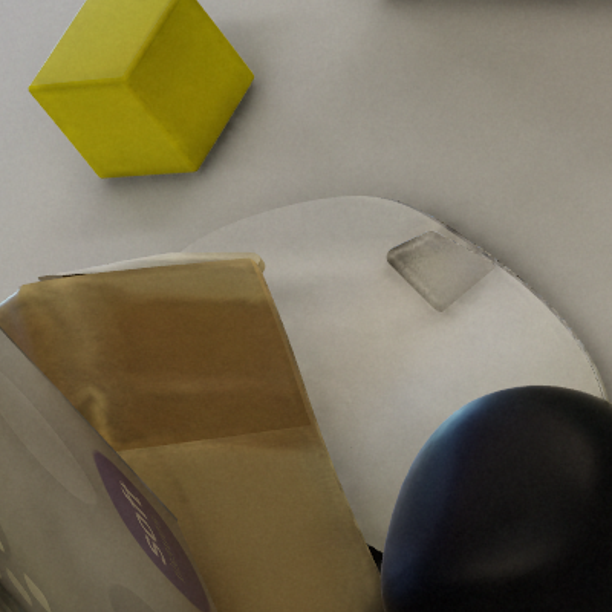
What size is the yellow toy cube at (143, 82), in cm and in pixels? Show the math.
Actual span: about 4.6 cm
Opposite edges: (81, 6), (204, 158)
Apparent span = sqrt((204 - 81)^2 + (158 - 6)^2) = 196 px
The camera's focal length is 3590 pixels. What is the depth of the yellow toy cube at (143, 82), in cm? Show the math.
Depth = focal length * actual span / apparent span = 3590 * 4.6 / 196 = 84.3 cm
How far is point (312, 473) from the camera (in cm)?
64.8
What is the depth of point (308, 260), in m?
0.746
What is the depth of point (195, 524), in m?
0.634
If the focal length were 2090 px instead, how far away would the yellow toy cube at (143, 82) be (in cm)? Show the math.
Depth = focal length * actual span / apparent span = 2090 * 4.6 / 196 = 49.1 cm
